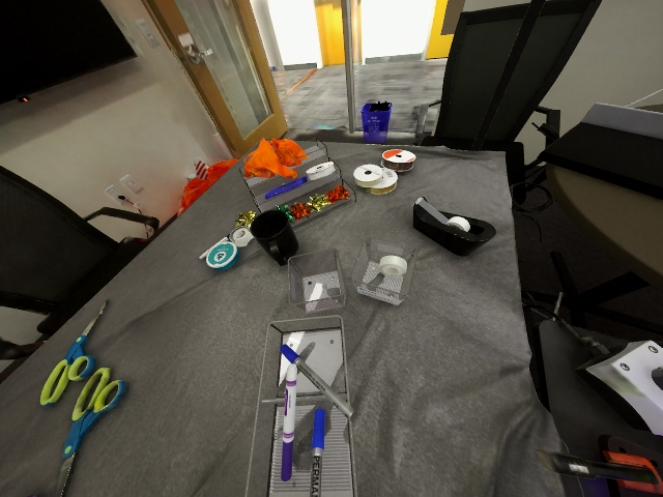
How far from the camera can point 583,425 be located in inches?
10.11

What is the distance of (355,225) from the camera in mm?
514

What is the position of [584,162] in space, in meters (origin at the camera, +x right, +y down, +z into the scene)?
(0.671, -0.229, 0.521)

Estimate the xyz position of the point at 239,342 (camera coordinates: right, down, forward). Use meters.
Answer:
(-0.179, 0.183, 0.385)

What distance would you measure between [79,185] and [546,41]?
8.111 feet

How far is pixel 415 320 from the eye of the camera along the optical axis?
1.186ft

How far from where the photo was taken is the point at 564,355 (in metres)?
0.300

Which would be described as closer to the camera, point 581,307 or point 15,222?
point 15,222

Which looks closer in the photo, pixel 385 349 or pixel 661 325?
pixel 385 349

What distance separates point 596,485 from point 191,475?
51.7 cm

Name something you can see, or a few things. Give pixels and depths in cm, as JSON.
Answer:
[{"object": "white ribbon spool", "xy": [366, 180], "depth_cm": 54.8}, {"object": "small clear tray", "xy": [322, 286], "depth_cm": 42.2}, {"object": "black tape dispenser", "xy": [469, 241], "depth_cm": 37.2}]

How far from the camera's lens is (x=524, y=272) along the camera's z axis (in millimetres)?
1087

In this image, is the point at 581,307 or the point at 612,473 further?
the point at 581,307

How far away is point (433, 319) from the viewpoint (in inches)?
14.09

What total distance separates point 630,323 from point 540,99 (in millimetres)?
1058

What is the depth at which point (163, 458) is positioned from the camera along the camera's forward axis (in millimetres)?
301

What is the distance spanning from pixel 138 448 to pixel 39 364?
339mm

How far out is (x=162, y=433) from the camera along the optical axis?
1.044 feet
